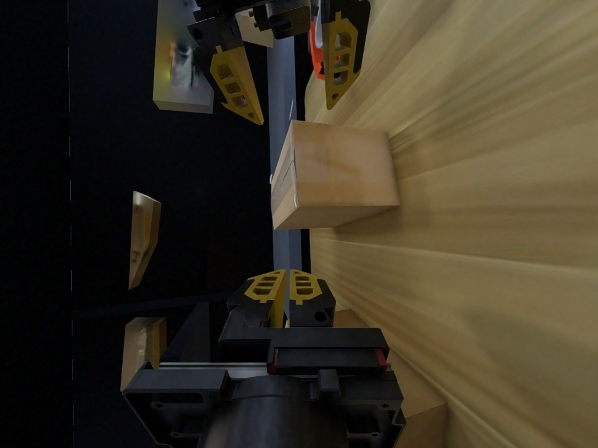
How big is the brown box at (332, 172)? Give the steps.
Real size ≈ 17.4 cm
Edges: (273, 175), (394, 169)
Size in pixels = √((394 - 273)² + (175 - 169)²) = 121 px
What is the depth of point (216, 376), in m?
0.07
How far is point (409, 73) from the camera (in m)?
0.20
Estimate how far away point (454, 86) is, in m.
0.16
